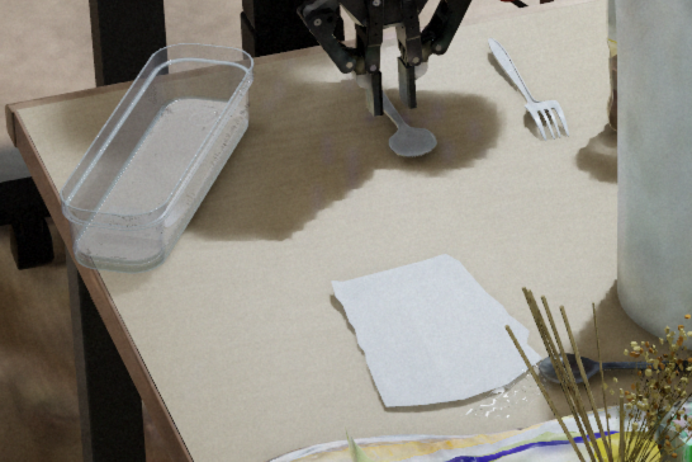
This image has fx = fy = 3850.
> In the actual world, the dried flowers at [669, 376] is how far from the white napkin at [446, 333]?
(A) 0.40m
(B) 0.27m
(A)
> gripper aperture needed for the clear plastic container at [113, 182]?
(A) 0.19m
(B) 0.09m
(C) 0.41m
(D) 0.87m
(B)
